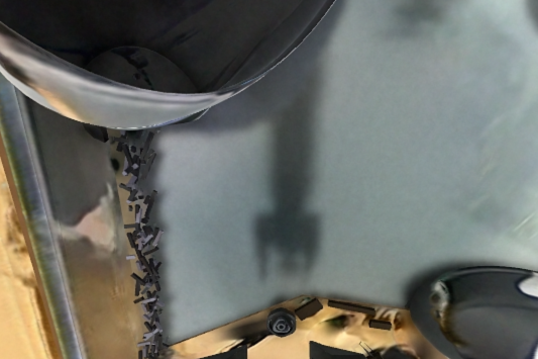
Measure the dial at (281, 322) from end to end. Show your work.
Real size ≈ 2.9 cm
Opposite edges: (266, 322), (295, 322)
Apparent size = 295 − 266 = 29 px
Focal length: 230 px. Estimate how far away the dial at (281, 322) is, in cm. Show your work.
Depth = focal length × real size / apparent size = 230 × 2.9 / 29 = 23.0 cm
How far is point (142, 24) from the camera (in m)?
0.159
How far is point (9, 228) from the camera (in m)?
0.212
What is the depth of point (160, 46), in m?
0.169
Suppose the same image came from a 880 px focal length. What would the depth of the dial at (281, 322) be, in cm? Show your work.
Depth = focal length × real size / apparent size = 880 × 2.9 / 29 = 88.0 cm
